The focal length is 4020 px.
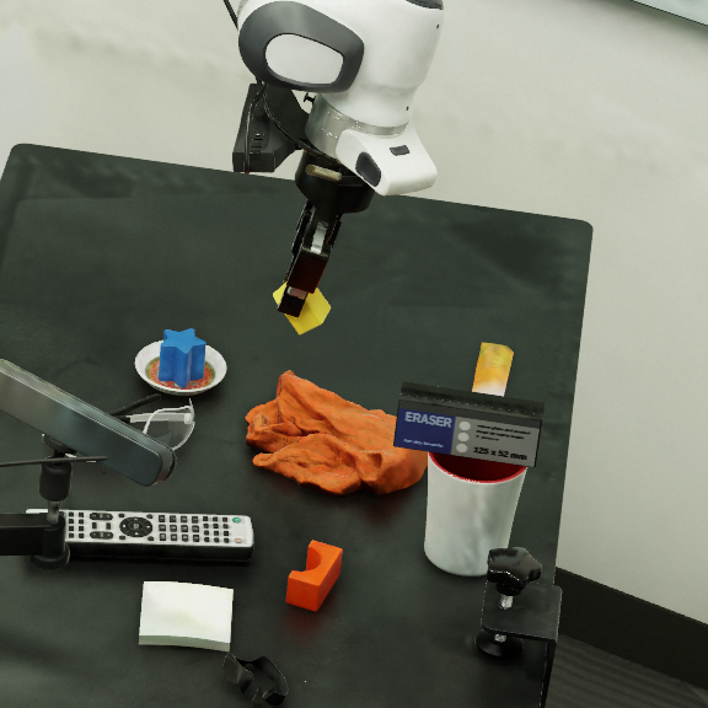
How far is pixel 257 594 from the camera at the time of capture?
11.562 feet

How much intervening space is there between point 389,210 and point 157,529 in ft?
2.085

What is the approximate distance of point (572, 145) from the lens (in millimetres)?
4508

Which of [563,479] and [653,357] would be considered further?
[653,357]

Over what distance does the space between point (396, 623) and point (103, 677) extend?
0.271 metres

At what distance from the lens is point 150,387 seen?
377.2 cm

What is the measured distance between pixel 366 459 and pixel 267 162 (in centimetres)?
28.9

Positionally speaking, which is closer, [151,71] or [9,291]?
[9,291]

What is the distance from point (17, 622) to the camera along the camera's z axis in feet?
11.348

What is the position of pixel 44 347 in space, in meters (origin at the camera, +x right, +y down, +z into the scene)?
(-0.293, -0.006, 3.811)

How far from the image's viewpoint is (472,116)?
4553 mm

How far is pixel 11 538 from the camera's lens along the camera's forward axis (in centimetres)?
318.4

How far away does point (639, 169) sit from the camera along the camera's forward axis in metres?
4.479

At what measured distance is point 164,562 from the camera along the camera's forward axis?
3550 millimetres

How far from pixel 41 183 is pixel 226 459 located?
1.624 ft

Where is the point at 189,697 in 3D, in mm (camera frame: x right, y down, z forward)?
(-139, 290, 3396)

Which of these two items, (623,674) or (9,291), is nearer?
(9,291)
